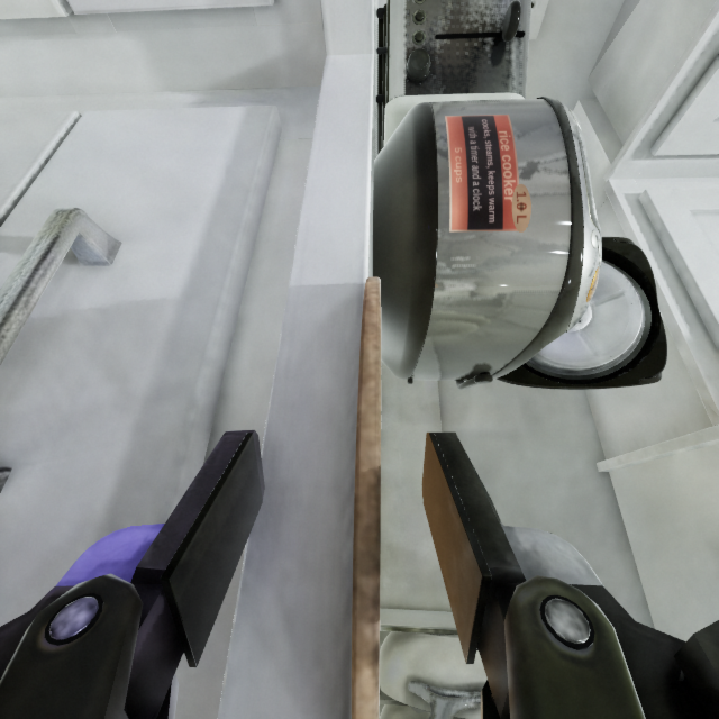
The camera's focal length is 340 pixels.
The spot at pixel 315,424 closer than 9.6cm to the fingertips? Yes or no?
yes
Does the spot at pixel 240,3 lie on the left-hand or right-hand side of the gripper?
left
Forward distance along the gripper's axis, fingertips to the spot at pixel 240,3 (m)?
around 0.268m
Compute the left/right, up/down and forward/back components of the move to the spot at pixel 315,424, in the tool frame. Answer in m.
left by 0.013m, down by 0.014m and forward by 0.034m
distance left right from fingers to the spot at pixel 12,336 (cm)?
left by 14.5cm
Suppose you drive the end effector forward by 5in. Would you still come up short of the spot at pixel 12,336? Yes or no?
no
